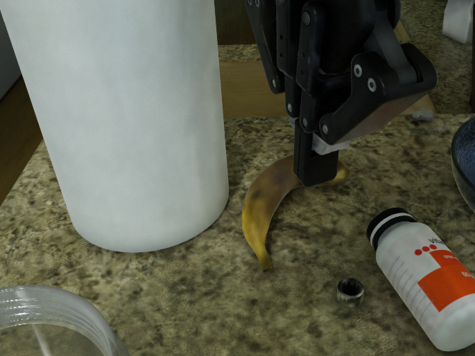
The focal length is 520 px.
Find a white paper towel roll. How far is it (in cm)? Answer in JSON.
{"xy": [83, 77], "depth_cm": 34.5}
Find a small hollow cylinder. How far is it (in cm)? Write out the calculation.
Location: (351, 289)
Edge pixels: (350, 277), (350, 307)
Size in pixels = 307 - 277 = 30 px
Physical size ≈ 2.2 cm
Depth = focal length × physical size / size in pixels = 520 × 2.2 / 30 = 38.1 cm
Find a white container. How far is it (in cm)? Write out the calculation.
Location: (425, 262)
Edge pixels: (404, 303), (456, 257)
Size in pixels = √((456 - 404)² + (303 - 257)²) = 69 px
Physical size ≈ 4.9 cm
Depth = focal length × physical size / size in pixels = 520 × 4.9 / 69 = 36.9 cm
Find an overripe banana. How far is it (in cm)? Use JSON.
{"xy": [280, 170], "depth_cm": 48.5}
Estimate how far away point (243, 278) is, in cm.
42.2
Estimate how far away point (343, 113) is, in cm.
22.5
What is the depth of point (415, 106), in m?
0.809
